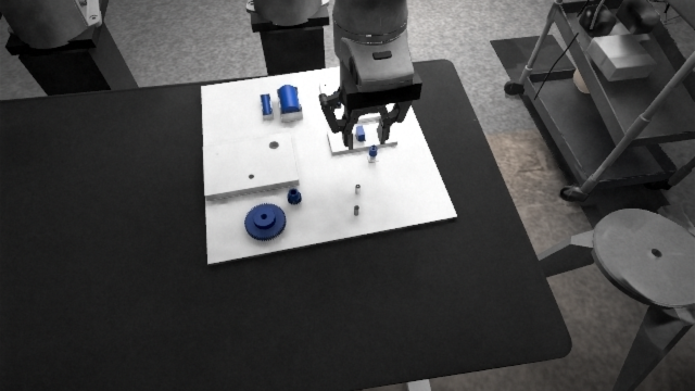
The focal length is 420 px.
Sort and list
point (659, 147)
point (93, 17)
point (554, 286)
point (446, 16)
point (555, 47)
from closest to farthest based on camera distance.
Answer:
point (93, 17) < point (554, 286) < point (659, 147) < point (555, 47) < point (446, 16)

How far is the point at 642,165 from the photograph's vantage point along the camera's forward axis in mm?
1600

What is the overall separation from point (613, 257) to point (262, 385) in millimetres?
850

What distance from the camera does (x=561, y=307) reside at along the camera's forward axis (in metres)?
1.371

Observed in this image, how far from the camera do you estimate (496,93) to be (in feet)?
6.308

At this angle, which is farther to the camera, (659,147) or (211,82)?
(659,147)

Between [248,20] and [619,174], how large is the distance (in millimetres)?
1875

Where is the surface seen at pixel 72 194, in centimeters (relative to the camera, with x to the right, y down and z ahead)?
(-44.7, -0.1, 68.6)

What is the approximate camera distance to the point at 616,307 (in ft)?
4.499

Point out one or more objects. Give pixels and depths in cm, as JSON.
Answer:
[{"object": "stool", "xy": [649, 275], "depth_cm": 95.0}, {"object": "large blue gear", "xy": [256, 225], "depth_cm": 62.7}, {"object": "grey box", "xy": [609, 49], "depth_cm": 139.3}, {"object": "large blue cylinder", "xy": [290, 95], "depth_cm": 76.0}]

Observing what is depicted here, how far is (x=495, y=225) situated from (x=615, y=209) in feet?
3.927

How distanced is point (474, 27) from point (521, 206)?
110.1 centimetres

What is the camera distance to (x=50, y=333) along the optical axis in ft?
1.845

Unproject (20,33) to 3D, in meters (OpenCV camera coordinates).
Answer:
(-0.667, -0.331, 0.860)

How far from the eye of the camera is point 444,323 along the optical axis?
572mm

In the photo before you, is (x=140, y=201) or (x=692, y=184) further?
(x=692, y=184)

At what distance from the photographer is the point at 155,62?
6.683 feet

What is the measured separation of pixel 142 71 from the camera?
2.002 metres
